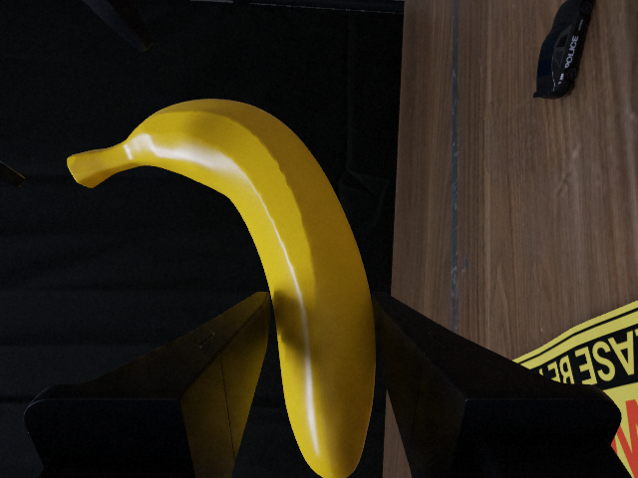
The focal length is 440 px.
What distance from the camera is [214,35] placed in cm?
87.1

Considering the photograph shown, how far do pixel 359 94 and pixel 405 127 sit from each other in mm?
147

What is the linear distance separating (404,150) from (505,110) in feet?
1.112

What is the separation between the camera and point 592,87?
0.308m

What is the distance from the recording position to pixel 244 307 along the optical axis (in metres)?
0.130

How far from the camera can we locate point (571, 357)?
290 mm

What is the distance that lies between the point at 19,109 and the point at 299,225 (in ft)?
2.795

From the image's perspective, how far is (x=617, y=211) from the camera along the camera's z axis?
0.274 meters

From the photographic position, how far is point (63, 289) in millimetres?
706

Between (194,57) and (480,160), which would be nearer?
(480,160)

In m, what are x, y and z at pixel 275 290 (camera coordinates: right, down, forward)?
(-0.015, 0.018, 0.150)

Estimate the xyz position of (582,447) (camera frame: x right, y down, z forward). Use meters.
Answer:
(0.047, 0.037, 0.078)

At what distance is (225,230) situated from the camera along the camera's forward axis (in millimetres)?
763

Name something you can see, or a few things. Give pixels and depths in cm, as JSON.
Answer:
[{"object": "black toy car", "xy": [549, 87], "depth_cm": 33.1}, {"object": "yellow toy banana", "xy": [332, 355], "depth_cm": 13.4}]

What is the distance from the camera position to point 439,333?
108 millimetres

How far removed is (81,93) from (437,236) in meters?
0.684

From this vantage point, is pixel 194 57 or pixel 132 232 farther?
pixel 194 57

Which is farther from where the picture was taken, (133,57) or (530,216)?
(133,57)
